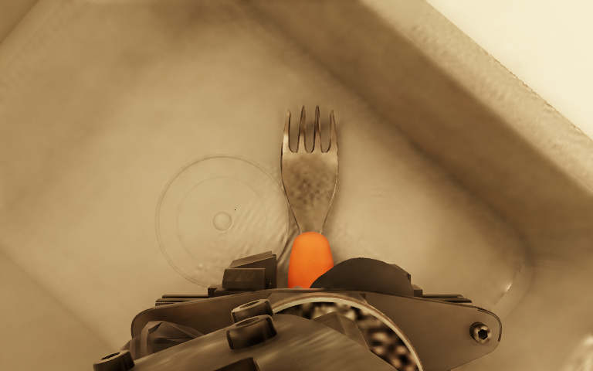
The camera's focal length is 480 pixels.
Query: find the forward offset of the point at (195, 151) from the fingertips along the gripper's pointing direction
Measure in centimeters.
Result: The point at (195, 151) is 0.5 centimeters ahead.
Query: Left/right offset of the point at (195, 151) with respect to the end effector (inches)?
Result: Best guess: 1.9 inches to the left.
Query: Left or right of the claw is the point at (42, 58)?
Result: The point at (42, 58)? left.
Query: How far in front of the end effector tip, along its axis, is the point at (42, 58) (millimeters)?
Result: It's 6 millimeters.
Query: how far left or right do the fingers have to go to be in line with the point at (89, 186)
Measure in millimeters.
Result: From here, 95 millimeters to the left.
